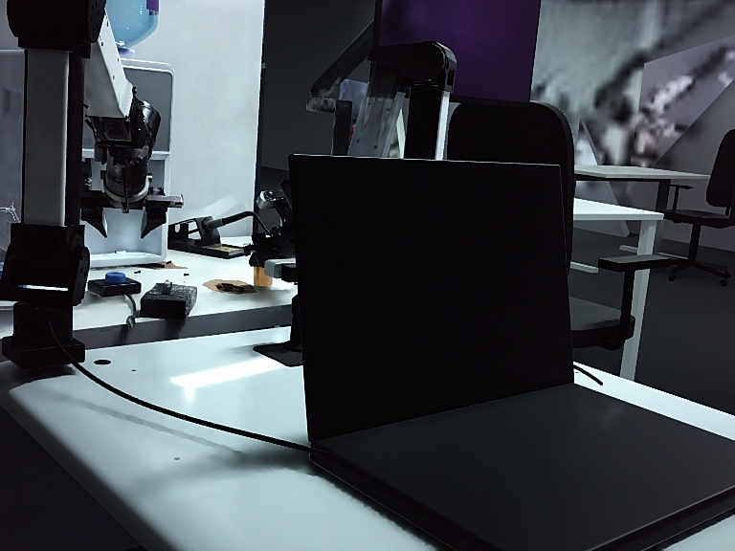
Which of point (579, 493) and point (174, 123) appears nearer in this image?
point (579, 493)

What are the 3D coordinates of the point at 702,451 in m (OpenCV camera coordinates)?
(0.317, 0.166, 0.804)

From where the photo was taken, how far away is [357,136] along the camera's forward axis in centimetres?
131.7

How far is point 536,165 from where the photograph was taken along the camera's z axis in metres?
0.956

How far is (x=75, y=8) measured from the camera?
882mm

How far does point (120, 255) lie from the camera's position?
1.591 metres

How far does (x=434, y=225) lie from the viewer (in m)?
0.849

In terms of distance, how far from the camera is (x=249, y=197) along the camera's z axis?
2.026 meters

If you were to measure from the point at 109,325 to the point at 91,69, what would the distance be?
1.178 feet

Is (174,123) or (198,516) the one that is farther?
(174,123)

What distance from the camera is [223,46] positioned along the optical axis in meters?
1.900

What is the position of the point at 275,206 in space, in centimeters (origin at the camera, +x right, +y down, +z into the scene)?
(-15.3, -11.5, 140.5)

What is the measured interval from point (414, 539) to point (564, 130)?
5.855 feet

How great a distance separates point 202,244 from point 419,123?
0.670m

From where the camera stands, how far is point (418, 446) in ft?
2.478

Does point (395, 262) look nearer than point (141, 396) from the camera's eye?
Yes

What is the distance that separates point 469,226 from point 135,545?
1.473 meters
